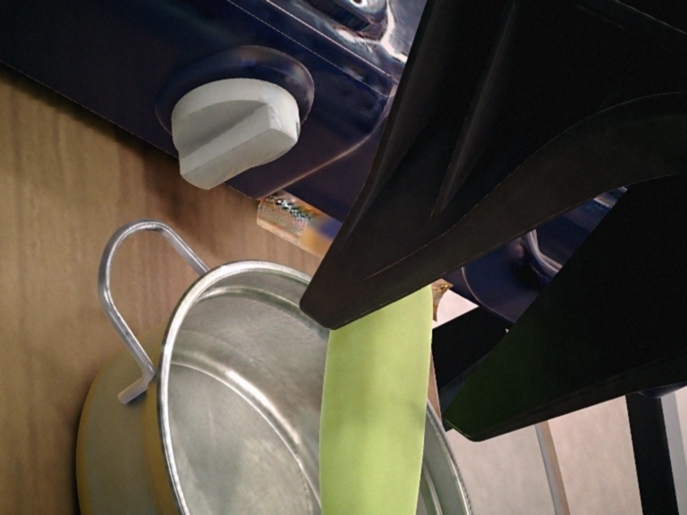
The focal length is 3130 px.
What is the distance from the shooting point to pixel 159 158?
68.6 centimetres

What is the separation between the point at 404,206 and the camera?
60.4cm

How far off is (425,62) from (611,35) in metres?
0.05

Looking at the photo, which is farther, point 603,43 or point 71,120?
point 71,120

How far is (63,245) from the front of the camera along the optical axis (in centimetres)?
64.6

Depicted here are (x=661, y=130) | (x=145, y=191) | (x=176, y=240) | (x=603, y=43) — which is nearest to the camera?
(x=661, y=130)

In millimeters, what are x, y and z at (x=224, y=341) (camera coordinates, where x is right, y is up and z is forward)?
(-25, -18, 665)

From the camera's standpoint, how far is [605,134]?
553 millimetres

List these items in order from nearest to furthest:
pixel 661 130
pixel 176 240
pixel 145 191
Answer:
pixel 661 130 < pixel 176 240 < pixel 145 191

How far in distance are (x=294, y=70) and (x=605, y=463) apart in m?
1.56

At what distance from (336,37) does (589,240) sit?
0.08 metres

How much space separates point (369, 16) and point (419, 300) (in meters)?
0.07

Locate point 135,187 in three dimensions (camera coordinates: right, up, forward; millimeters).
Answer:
(-45, 15, 674)

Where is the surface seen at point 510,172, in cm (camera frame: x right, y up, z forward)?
(3.1, 1.6, 58.5)

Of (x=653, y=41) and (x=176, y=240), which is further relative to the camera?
(x=176, y=240)

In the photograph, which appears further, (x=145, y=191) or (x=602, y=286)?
(x=145, y=191)

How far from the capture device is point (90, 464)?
61.1 centimetres

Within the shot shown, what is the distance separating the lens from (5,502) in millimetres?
599

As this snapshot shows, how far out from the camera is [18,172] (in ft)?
2.11

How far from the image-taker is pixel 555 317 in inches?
25.00

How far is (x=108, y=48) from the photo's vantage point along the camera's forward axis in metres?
0.65

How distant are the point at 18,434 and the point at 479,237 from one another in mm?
100

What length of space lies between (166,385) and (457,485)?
9.3 centimetres
